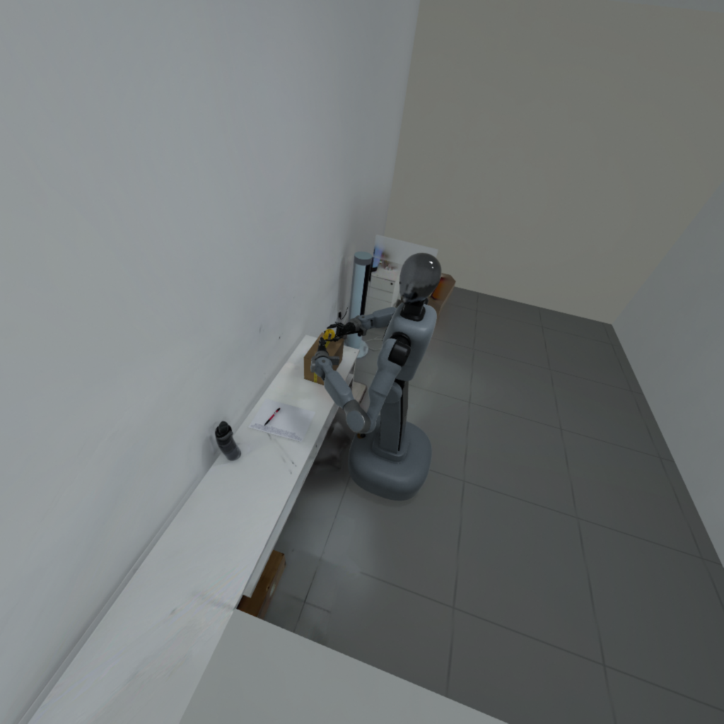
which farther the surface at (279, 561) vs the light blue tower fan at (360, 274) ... light blue tower fan at (360, 274)
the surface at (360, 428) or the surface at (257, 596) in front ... surface at (360, 428)
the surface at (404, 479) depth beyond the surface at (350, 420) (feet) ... 2.2
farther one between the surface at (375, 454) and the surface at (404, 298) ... surface at (375, 454)
